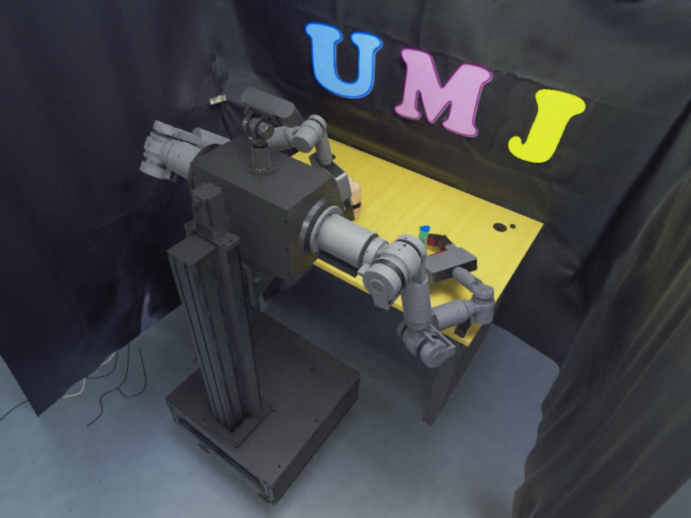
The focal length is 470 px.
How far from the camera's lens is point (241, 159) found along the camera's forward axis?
3.954ft

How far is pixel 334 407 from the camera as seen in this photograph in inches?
67.49

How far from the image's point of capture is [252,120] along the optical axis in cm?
109.2

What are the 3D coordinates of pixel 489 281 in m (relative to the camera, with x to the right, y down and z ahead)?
(0.533, 0.082, 1.749)

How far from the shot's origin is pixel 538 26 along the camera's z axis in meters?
1.538

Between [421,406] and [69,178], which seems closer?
[69,178]

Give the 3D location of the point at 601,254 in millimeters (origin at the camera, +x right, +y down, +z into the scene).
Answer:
(1039, -16, 1912)

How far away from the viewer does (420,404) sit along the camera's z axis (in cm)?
218.8

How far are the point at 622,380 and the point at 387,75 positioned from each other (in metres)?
1.371

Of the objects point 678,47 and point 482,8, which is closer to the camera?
point 678,47

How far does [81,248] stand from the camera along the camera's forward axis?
1856 mm

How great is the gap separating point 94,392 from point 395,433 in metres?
1.381

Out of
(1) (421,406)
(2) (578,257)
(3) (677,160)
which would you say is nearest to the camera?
(3) (677,160)

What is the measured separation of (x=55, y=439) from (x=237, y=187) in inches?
62.81

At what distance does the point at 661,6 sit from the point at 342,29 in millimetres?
1057

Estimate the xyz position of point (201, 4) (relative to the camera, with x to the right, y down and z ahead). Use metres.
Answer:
(-0.565, -1.005, 1.854)

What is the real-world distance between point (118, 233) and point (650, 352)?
1945 millimetres

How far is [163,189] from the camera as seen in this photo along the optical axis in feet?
7.030

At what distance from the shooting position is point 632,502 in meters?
0.758

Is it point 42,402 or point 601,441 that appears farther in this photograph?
point 42,402

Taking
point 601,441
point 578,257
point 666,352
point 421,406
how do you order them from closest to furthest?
point 666,352 < point 601,441 < point 578,257 < point 421,406

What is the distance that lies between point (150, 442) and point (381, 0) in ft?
6.534

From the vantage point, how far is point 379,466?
77.58 inches
